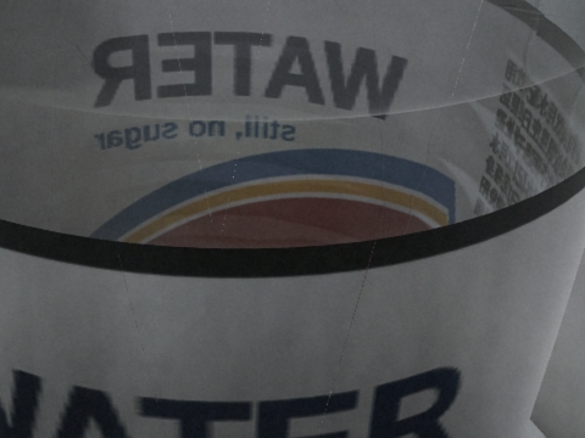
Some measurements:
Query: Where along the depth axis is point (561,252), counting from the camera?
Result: Close to 6.3 cm.
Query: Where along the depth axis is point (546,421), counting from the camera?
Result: Close to 30.3 cm.
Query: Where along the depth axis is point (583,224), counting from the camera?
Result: Close to 6.5 cm.
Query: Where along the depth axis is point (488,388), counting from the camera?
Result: Close to 6.4 cm.
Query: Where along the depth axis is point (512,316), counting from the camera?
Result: Close to 6.2 cm.
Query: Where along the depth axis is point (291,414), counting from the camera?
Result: Close to 5.7 cm.
